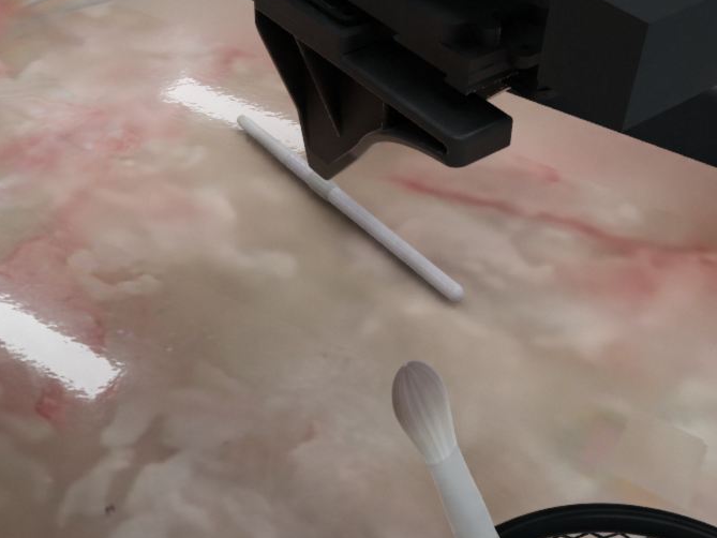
Q: what is distance of the white brush located at column 372, row 225 to the camera
(Unit: centimetres) Return JSON.
A: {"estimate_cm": 38.8}
Q: Is the distance from the camera to the black mesh holder located at column 660, row 525 greater than the distance to the point at column 212, row 492? Return JSON.
A: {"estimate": false}
Q: From this vantage point, how far off is the point at column 691, row 168? (Unit: centimetres) Return JSON.
A: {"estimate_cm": 43.7}
Q: How far does the point at column 524, row 43 lie from the point of view of this shot? (Unit: centimetres) Return JSON.
A: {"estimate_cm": 25.3}
Q: At what distance from the camera does the point at column 478, row 389 appear? (Unit: centimetres) Return JSON.
A: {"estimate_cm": 33.2}
